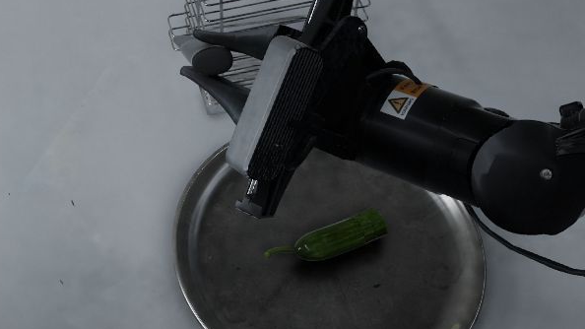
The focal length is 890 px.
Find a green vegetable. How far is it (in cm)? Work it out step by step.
Position in the image: (340, 241)
Edge pixels: (309, 232), (320, 260)
Apparent size = √((320 − 309)² + (260 − 232)²) = 30 px
Actual size ≈ 2.4 cm
Depth = focal length × actual size / apparent size = 890 × 2.4 / 30 = 71.2 cm
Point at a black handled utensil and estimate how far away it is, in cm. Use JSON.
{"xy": [209, 56], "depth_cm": 56.0}
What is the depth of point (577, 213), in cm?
43.8
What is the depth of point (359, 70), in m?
0.491
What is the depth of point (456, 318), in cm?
71.6
